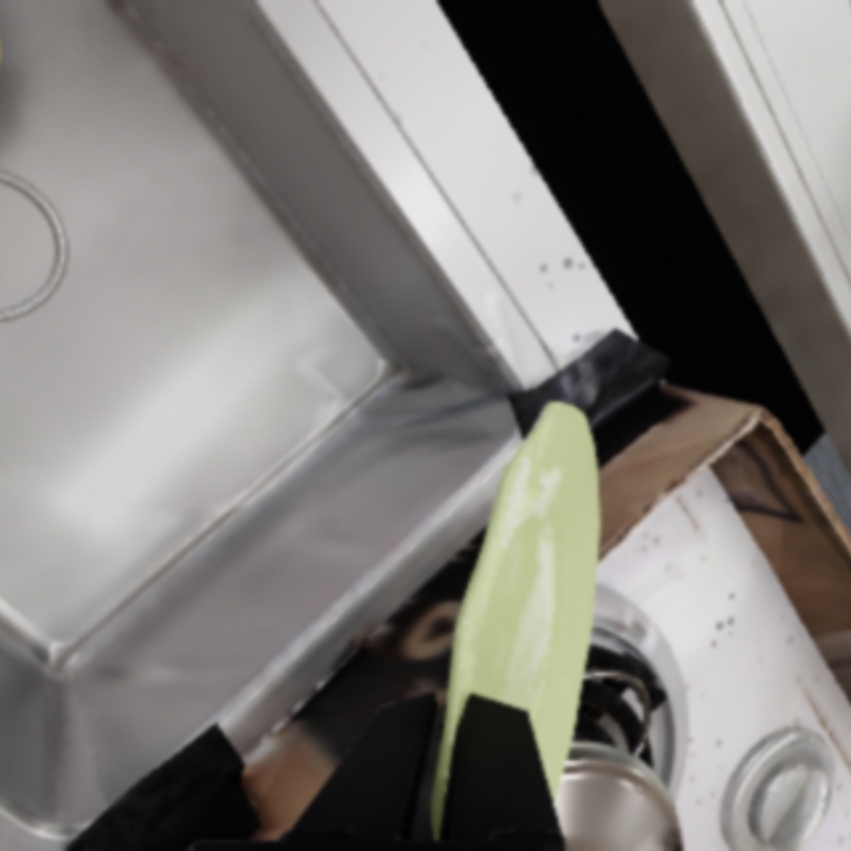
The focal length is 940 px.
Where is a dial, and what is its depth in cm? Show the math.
Pixel: (788, 820)
Endpoints: (755, 839), (824, 771)
Span in pixels = √((824 - 755)² + (839 - 771)²) = 97 px
Physical span ≈ 3.4 cm
Distance = focal length · physical span / span in pixels = 940 · 3.4 / 97 = 32.9 cm
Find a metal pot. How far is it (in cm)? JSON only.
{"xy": [586, 748], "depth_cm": 22.4}
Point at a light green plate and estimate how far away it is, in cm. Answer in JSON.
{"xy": [546, 573], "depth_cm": 17.5}
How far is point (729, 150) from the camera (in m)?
0.259
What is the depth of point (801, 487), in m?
0.254
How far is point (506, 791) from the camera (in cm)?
11.1
